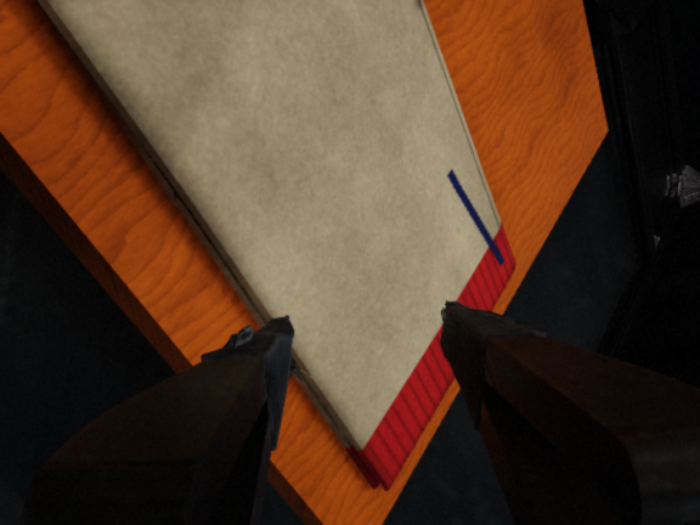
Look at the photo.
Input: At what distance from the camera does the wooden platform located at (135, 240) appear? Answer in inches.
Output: 7.1
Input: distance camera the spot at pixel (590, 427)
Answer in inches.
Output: 3.2
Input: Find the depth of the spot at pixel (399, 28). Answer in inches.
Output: 9.9
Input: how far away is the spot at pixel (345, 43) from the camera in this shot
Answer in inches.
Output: 9.0
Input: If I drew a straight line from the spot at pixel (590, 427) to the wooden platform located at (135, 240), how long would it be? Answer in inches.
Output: 5.6
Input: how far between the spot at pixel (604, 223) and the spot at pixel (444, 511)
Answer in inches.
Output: 16.1
